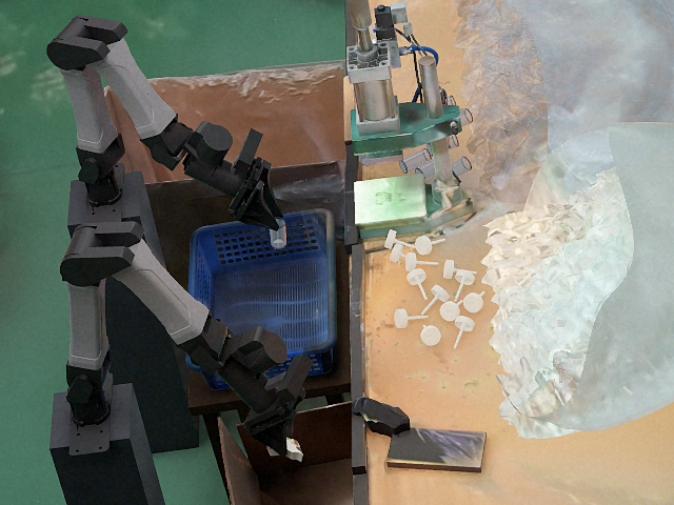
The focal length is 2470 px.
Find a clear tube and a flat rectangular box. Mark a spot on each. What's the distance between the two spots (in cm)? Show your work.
Clear tube: pixel (278, 239), depth ≈ 462.7 cm
Flat rectangular box: pixel (438, 457), depth ≈ 406.3 cm
Gap in the image plane ≈ 45.5 cm
Depth gap = 462.7 - 406.3 = 56.4 cm
Straight-line distance = √(gap in the image plane² + depth gap²) = √(45.5² + 56.4²) = 72.5 cm
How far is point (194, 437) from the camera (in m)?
5.077
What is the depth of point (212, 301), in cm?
479.1
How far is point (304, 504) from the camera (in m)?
4.391
